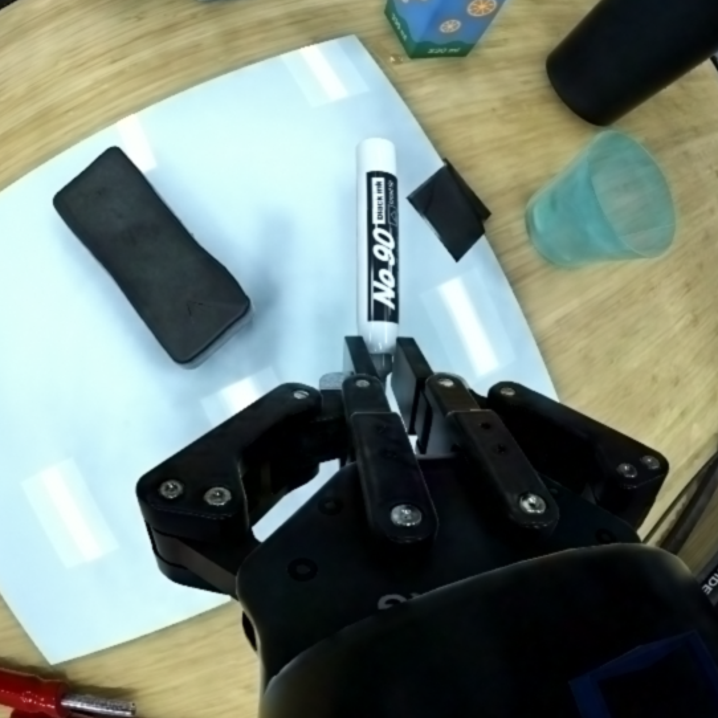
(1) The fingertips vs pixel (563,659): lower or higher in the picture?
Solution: higher
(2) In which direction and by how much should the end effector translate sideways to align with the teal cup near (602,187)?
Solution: right 17.6 cm
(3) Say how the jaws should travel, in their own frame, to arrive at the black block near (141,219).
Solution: left 11.2 cm, up 4.9 cm, forward 6.6 cm
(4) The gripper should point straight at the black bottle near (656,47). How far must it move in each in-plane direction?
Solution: right 20.3 cm, up 18.6 cm
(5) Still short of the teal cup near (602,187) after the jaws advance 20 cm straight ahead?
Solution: no
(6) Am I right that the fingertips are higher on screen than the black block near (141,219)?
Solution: no
